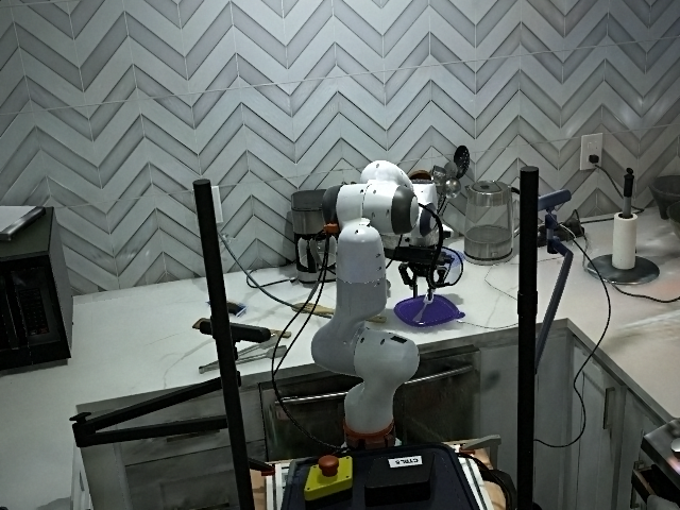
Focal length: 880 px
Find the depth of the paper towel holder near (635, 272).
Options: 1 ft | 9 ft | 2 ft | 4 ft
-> 9 ft
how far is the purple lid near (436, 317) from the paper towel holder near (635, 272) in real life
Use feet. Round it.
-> 2 ft
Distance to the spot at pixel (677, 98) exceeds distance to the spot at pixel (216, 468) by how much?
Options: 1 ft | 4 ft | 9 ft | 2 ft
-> 2 ft
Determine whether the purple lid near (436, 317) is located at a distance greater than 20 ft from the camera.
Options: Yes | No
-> No
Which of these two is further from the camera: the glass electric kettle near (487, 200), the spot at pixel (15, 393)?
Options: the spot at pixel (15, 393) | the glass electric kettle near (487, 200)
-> the glass electric kettle near (487, 200)
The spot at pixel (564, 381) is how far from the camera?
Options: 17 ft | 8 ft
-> 8 ft
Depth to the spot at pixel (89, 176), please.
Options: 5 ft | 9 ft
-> 9 ft
